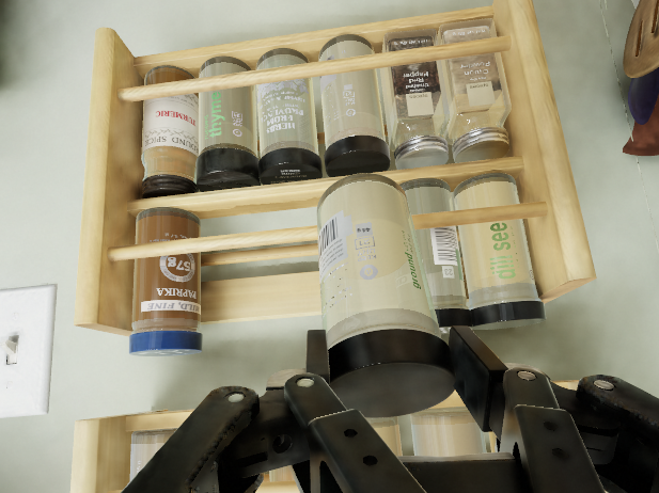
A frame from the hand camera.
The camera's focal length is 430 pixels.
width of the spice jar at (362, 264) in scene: 45 mm
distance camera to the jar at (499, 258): 286 mm
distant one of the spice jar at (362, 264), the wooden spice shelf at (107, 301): the wooden spice shelf
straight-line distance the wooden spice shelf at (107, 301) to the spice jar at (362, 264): 200 mm
